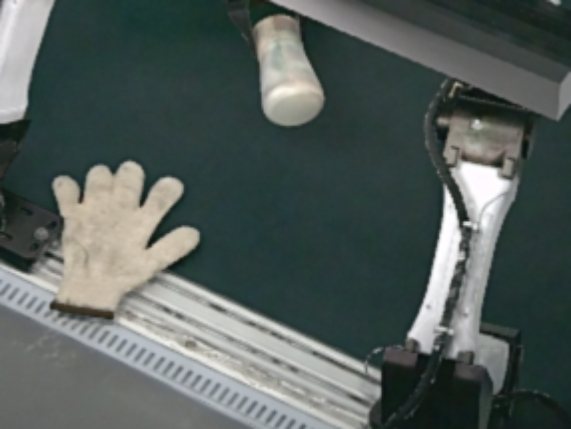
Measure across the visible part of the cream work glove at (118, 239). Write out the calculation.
Real span ≈ 14.3 cm
Endpoints: (61, 239), (197, 241)
Span in pixels = sqrt((197 - 61)^2 + (241 - 239)^2) = 136 px
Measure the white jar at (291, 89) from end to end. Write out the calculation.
Real span ≈ 9.2 cm
Endpoints: (287, 39), (294, 125)
Span in pixels = sqrt((294 - 287)^2 + (125 - 39)^2) = 86 px
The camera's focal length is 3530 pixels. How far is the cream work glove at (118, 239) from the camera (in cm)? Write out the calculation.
Depth = focal length * real span / span in pixels = 3530 * 14.3 / 136 = 371.2 cm
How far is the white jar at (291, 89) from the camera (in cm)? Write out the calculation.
Depth = focal length * real span / span in pixels = 3530 * 9.2 / 86 = 377.6 cm
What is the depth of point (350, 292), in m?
3.692
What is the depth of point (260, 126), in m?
3.862
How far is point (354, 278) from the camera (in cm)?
370.5
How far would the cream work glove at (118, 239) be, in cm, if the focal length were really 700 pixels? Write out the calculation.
Depth = focal length * real span / span in pixels = 700 * 14.3 / 136 = 73.6 cm
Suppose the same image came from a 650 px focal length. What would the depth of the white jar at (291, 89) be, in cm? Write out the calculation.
Depth = focal length * real span / span in pixels = 650 * 9.2 / 86 = 69.5 cm
